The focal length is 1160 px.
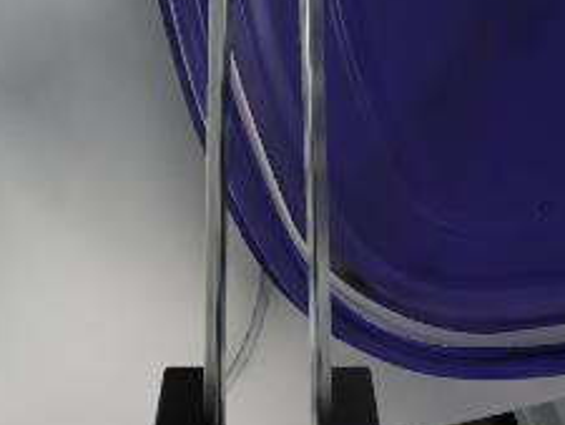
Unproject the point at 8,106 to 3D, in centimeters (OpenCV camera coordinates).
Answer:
(-6.7, -2.6, 28.1)

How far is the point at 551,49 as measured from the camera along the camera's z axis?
228 millimetres

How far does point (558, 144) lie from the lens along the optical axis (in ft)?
0.774

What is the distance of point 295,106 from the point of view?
0.762ft

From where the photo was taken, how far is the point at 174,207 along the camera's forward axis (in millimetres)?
291

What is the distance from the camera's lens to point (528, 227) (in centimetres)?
24.2

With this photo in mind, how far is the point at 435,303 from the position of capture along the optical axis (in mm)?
249

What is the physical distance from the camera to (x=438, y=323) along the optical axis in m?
0.252

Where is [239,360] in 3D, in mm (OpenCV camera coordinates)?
(-11, 38, 303)

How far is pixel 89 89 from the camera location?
280mm

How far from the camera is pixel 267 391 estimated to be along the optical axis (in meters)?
0.311
